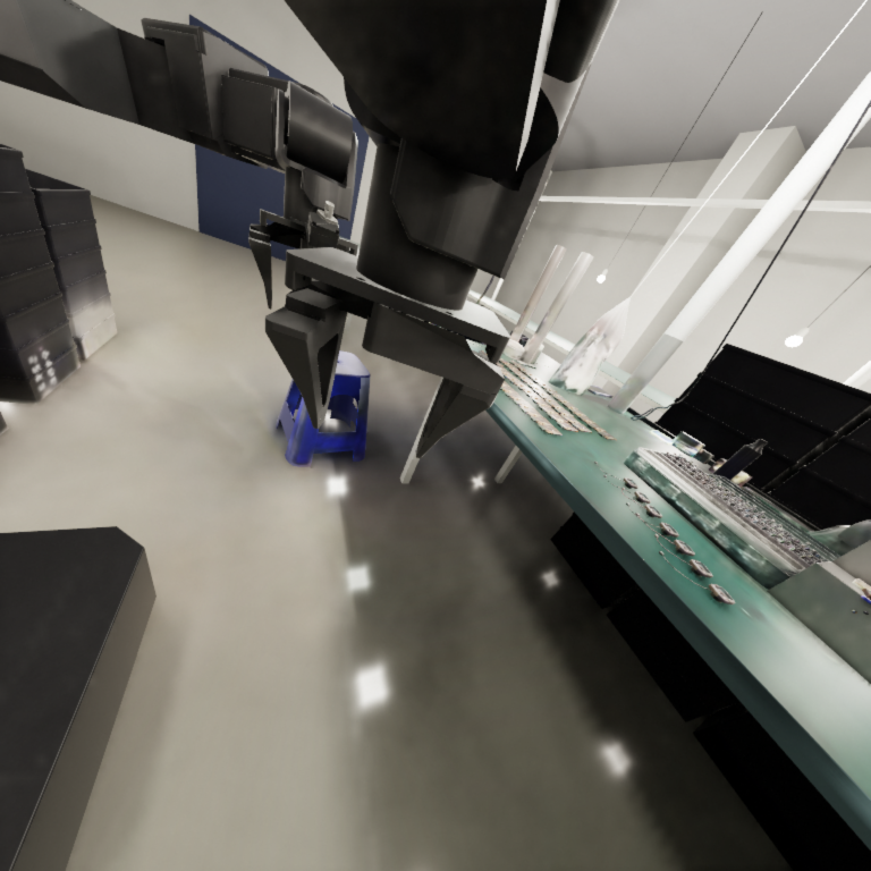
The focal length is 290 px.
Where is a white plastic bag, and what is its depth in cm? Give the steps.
Position in the image: (609, 335)
Edges: (583, 335), (609, 355)
Apparent size = √((609 - 583)² + (355 - 335)²) = 33 px
Real size ≈ 12.0 cm
Depth = focal length × real size / apparent size = 290 × 12.0 / 33 = 105.5 cm
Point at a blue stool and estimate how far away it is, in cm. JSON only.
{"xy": [303, 447], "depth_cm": 127.0}
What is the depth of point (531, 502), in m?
1.742
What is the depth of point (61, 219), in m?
1.145
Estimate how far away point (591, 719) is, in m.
0.904
